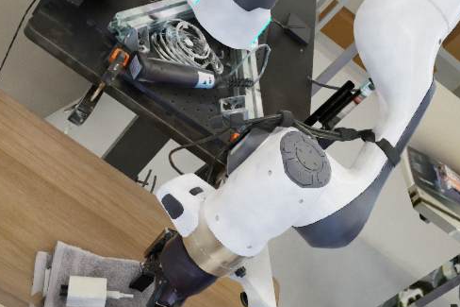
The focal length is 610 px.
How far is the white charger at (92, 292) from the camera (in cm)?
79.8
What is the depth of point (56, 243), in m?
0.842
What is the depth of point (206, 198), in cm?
69.7
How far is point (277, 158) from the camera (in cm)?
62.7
